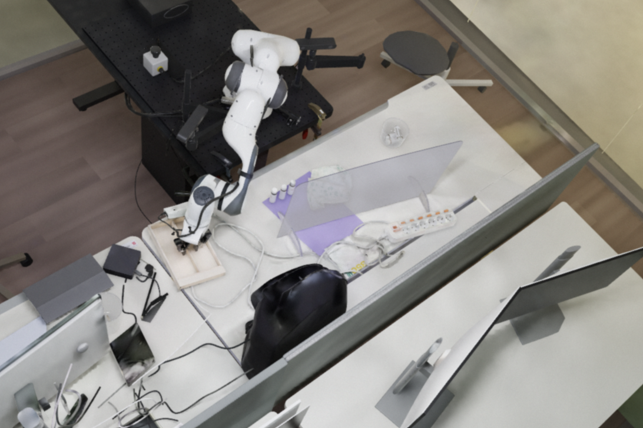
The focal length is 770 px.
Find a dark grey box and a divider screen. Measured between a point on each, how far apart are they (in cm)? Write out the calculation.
Dark grey box: pixel (85, 281), depth ≈ 264.7 cm
Divider screen: pixel (370, 190), depth ≈ 296.0 cm
Offset in the image plane ≈ 104.2 cm
Depth offset = 296.0 - 264.7 = 31.3 cm
Distance = √(offset in the image plane² + depth offset²) = √(104.2² + 31.3²) = 108.8 cm
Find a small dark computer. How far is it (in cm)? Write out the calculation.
Pixel: (122, 261)
Opposite edges: (106, 257), (137, 265)
Span in pixels = √((137 - 106)² + (265 - 257)²) = 32 px
Physical span ≈ 11.0 cm
Distance from the camera = focal length · physical span / span in pixels = 770 · 11.0 / 32 = 264.7 cm
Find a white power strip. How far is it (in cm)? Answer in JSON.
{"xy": [446, 216], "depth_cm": 317.5}
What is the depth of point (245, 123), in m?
2.55
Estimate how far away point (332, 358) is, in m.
2.77
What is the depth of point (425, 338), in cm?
289.7
